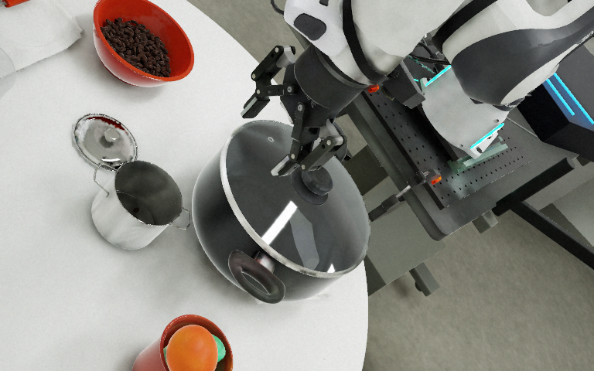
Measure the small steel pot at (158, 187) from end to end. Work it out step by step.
Physical size ≈ 11.0 cm
Opposite edges: (92, 217), (175, 182)
Size in the image = sqrt((175 - 92)^2 + (217 - 182)^2) = 90 px
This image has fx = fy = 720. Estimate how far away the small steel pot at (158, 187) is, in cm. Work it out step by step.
Distance from the camera = focal length * physical size / size in the image = 720 * 11.0 / 90 = 88.0 cm
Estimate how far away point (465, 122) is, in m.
1.31
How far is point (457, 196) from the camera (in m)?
1.31
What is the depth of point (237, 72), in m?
1.23
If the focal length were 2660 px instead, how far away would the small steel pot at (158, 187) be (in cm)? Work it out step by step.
Distance from the camera = focal length * physical size / size in the image = 2660 * 11.0 / 90 = 325.1 cm
